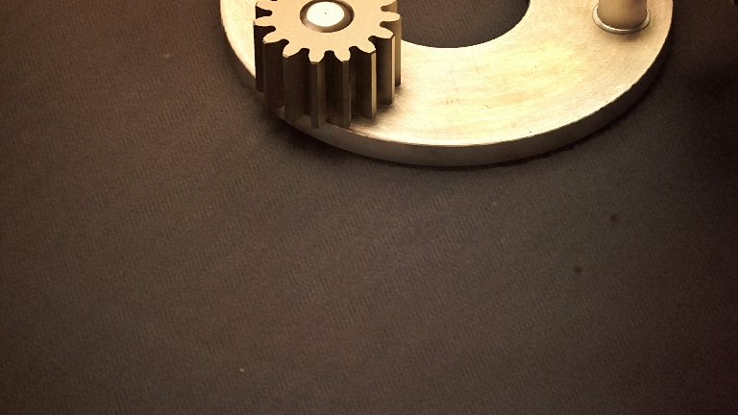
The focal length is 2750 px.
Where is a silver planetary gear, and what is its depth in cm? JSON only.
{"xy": [287, 60], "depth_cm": 77.6}
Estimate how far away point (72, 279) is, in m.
0.76
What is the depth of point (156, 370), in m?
0.73
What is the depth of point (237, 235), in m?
0.77
